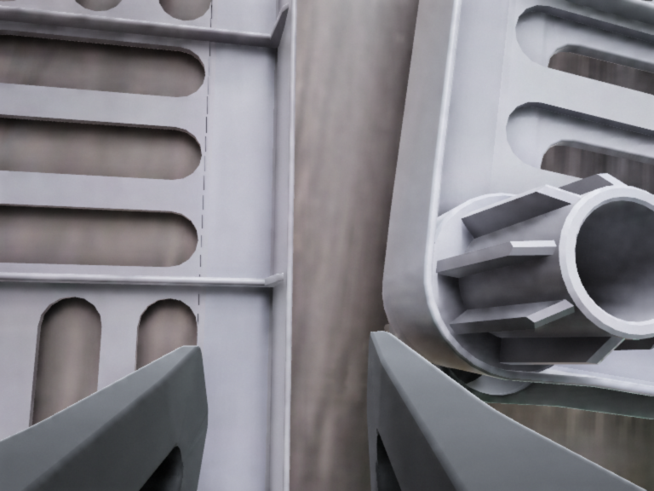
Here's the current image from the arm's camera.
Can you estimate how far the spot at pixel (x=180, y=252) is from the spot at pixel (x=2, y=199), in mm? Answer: approx. 38 millimetres
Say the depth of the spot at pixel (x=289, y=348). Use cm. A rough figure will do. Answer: approx. 10 centimetres
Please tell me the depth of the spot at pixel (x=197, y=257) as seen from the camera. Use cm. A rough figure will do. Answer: approx. 12 centimetres
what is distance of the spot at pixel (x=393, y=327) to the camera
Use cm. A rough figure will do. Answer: approx. 8 centimetres
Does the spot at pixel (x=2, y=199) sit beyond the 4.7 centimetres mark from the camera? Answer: yes
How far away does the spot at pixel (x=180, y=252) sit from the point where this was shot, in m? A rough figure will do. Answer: approx. 0.12 metres
